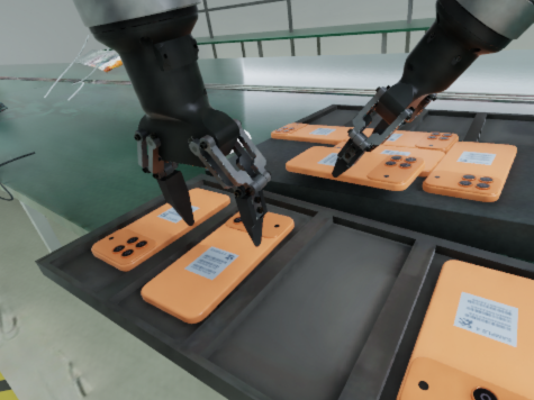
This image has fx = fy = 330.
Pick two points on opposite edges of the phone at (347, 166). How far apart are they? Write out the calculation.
True size ~ 16.6 cm
Opposite edges: (287, 160), (418, 175)
Size in pixels = sqrt((418 - 287)**2 + (175 - 160)**2) = 132 px
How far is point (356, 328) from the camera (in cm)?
25.1
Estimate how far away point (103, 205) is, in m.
0.511
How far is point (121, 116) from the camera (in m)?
1.047
